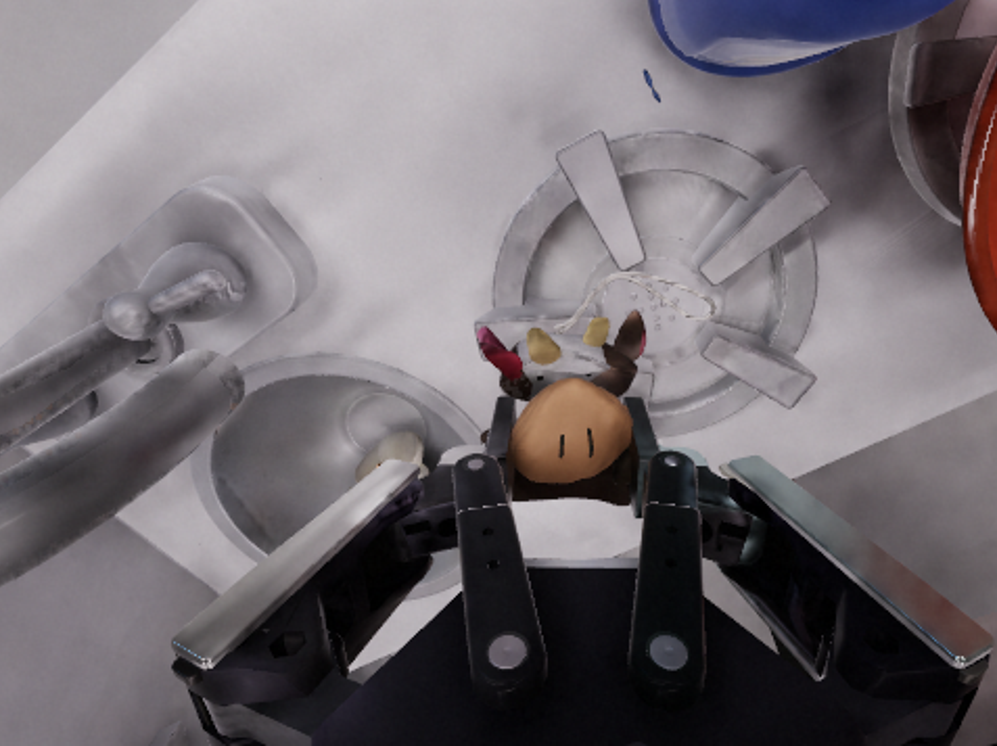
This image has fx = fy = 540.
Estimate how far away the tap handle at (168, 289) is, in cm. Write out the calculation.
True span ≈ 4.8 cm
Edges: (102, 309), (244, 268)
Span in pixels = √((244 − 102)² + (309 − 268)²) = 148 px
Depth = focal length × true span ÷ span in pixels = 540 × 4.8 ÷ 148 = 17.5 cm
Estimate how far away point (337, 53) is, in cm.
19.2
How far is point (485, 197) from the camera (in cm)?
21.3
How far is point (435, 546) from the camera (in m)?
0.135
